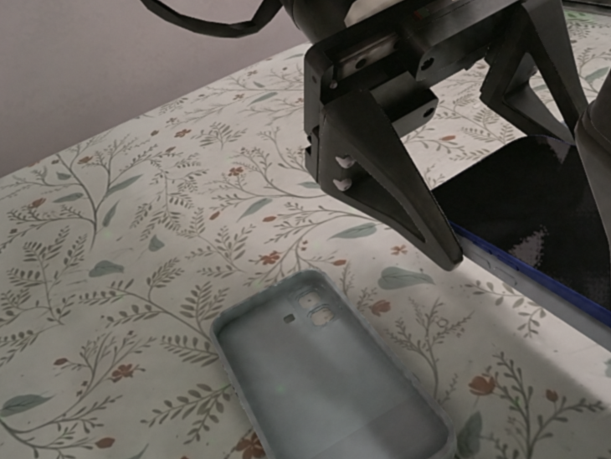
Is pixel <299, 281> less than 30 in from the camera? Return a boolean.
true
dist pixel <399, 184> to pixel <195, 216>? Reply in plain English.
The distance is about 10.6 in.
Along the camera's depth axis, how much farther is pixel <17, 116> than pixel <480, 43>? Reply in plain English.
That's about 17.1 in.
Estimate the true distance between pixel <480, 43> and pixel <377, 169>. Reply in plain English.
Estimated: 3.3 in.
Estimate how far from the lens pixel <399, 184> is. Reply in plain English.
The depth is 9.3 in.
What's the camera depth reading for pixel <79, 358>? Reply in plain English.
Approximately 14.8 in.
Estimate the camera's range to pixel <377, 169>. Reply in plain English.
Around 9.3 in.
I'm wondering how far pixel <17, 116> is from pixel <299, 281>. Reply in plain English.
Straight line: 19.4 in.
